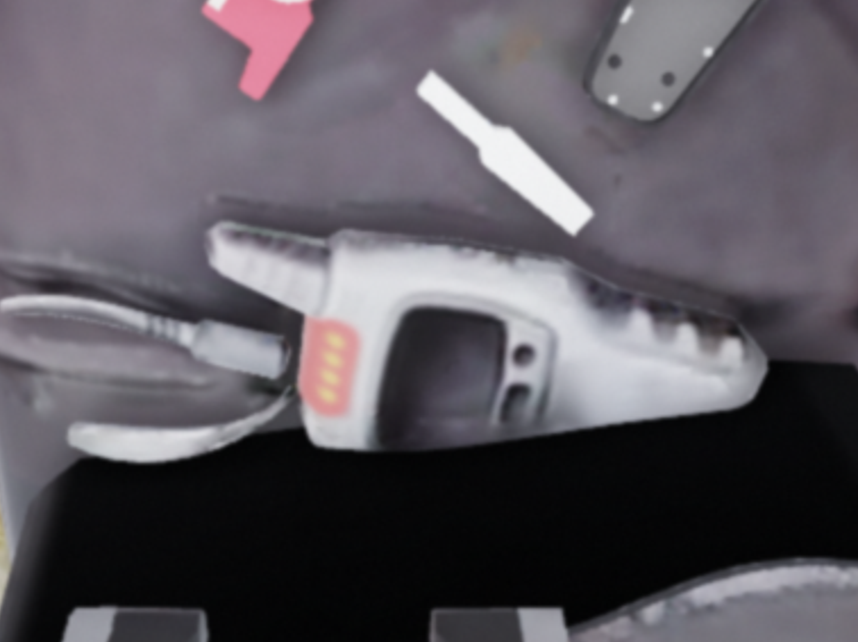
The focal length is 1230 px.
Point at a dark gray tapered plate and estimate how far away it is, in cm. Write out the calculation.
Position in the image: (657, 7)
Opposite edges: (613, 6), (717, 65)
Size in pixels = sqrt((717 - 613)^2 + (65 - 6)^2) = 120 px
True size: about 2.7 cm
Depth = focal length * true size / size in pixels = 1230 * 2.7 / 120 = 27.7 cm
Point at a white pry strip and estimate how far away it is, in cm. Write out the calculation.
Position in the image: (500, 155)
Opposite edges: (426, 76), (579, 228)
Size in pixels = sqrt((579 - 426)^2 + (228 - 76)^2) = 216 px
True size: about 5.3 cm
Depth = focal length * true size / size in pixels = 1230 * 5.3 / 216 = 30.2 cm
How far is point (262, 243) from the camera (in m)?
0.286
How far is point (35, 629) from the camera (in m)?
0.281
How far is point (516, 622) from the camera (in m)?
0.135
